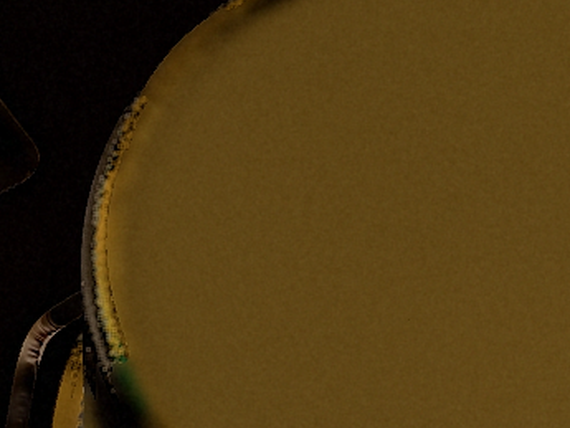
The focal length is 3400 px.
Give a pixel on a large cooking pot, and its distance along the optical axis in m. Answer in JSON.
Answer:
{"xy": [494, 217], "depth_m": 1.095}

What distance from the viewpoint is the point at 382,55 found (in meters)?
1.124

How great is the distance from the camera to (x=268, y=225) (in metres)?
1.090

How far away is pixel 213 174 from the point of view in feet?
3.604

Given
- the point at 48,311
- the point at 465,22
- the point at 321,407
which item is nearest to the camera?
the point at 321,407

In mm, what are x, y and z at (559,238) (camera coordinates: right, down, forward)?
(88, 8, 1092)

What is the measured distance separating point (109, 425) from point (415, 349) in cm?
10.4

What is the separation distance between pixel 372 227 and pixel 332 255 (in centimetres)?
1.7

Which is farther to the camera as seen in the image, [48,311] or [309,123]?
[48,311]

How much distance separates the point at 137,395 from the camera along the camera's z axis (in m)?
1.063

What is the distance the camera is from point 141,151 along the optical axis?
3.617 ft

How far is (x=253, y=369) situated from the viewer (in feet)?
3.491

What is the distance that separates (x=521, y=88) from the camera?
1120mm

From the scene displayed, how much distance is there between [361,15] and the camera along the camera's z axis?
1131 mm

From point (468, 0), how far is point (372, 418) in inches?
6.29

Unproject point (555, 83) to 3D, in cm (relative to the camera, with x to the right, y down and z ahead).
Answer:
(8.9, -4.3, 112.1)

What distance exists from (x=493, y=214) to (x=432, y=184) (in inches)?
0.87
